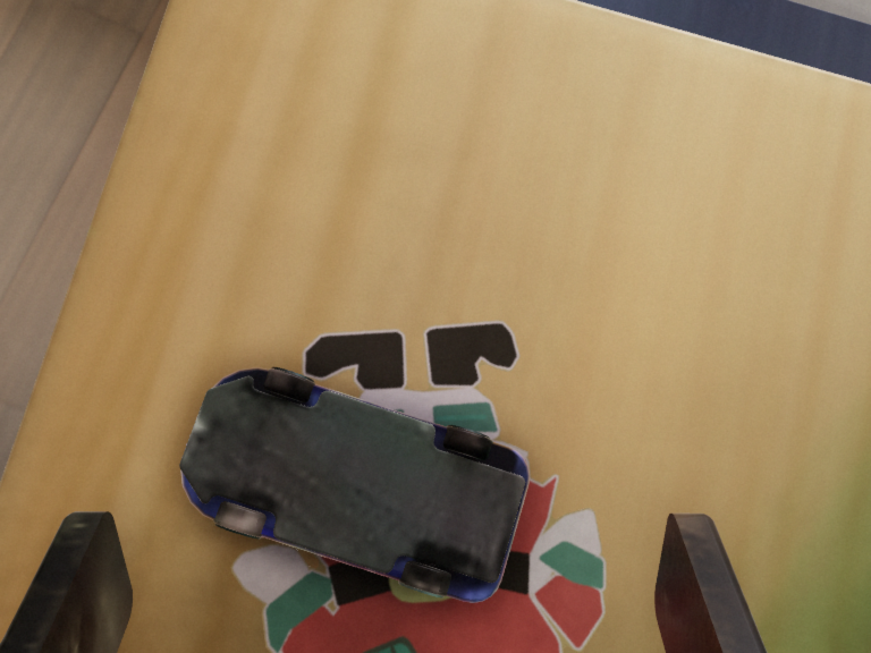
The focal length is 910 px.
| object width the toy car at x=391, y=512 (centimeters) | 3.1 |
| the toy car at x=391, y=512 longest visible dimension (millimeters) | 67 |
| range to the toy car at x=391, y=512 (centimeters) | 17.9 |
